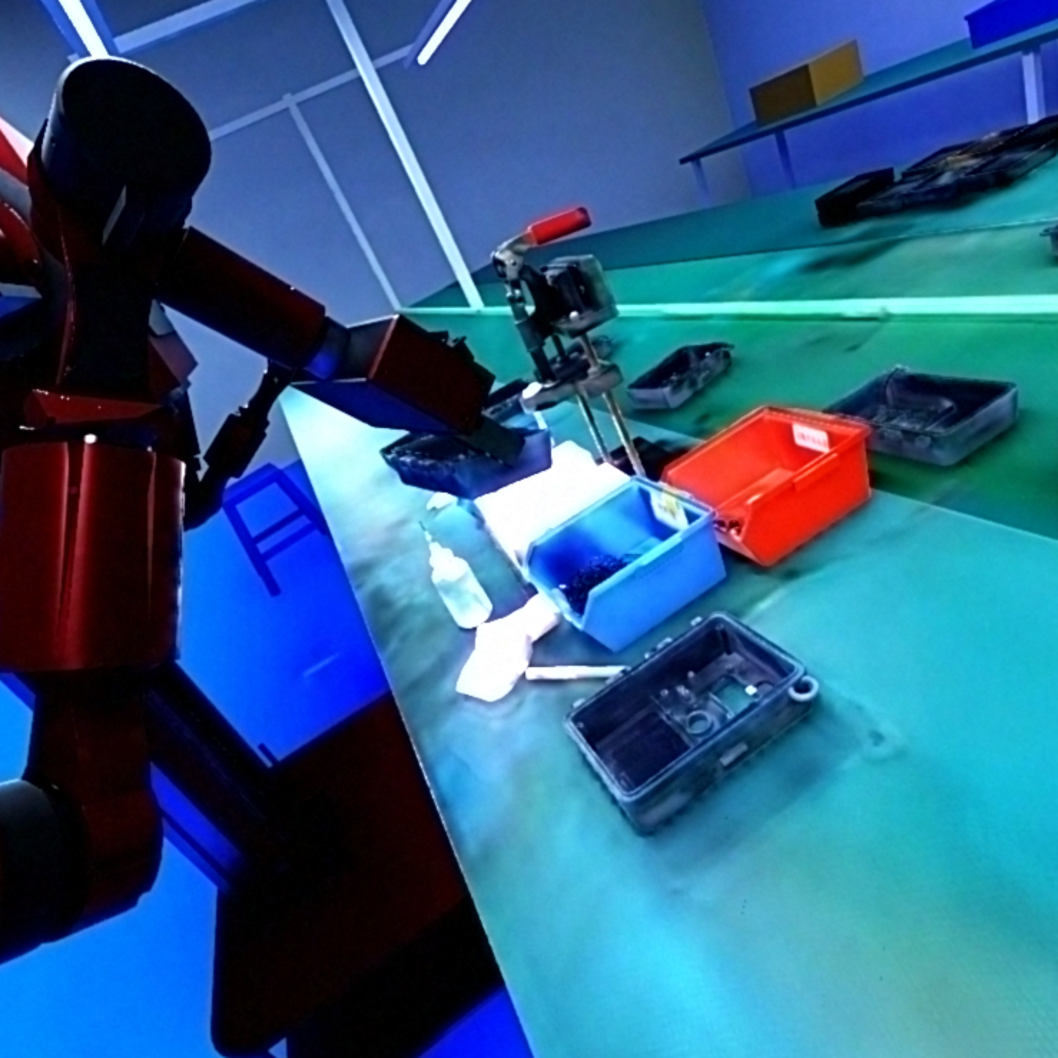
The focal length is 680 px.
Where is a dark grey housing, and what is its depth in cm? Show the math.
Position in the image: (629, 709)
Endpoints: (600, 776), (775, 644)
Span in the image = sqrt((775 - 600)^2 + (776 - 644)^2) = 219 px
Actual span ≈ 13.8 cm
Depth = focal length * actual span / span in the image = 680 * 13.8 / 219 = 42.8 cm
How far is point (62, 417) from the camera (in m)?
0.291
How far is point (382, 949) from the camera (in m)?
0.862
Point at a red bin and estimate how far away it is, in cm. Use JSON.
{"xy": [796, 458], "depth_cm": 63.8}
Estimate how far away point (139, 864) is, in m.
0.282
